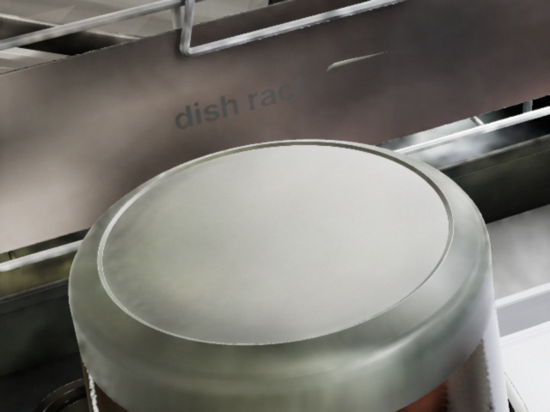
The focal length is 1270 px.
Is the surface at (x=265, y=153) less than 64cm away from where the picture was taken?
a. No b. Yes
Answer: b. Yes
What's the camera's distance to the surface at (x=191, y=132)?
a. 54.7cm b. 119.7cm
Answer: a. 54.7cm
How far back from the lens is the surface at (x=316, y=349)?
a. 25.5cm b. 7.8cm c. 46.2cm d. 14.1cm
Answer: a. 25.5cm
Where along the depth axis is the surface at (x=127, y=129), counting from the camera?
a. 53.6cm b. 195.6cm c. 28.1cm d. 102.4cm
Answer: a. 53.6cm
